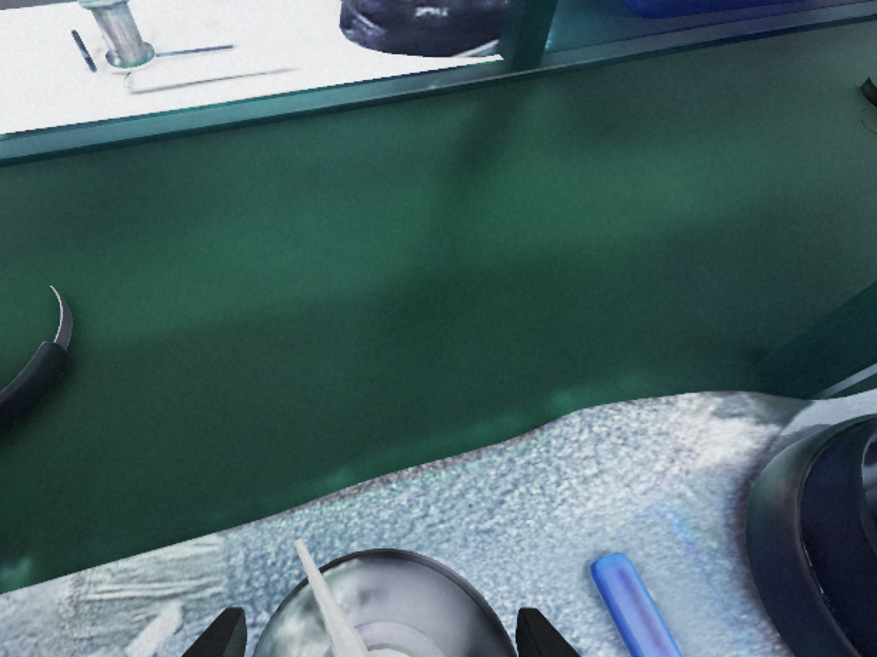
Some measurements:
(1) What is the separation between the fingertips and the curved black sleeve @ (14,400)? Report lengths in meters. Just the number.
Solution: 0.328
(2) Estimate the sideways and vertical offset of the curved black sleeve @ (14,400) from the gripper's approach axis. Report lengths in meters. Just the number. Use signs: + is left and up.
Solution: [0.252, -0.036]
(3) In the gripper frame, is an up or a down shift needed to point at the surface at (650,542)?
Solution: down
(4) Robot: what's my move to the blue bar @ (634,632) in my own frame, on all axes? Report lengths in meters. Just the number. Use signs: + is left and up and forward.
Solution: [-0.132, -0.121, 0.102]
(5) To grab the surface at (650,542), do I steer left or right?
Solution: right
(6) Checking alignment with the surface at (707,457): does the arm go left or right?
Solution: right
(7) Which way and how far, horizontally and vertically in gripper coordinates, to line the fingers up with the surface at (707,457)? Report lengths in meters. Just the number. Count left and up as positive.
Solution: [-0.211, -0.065]
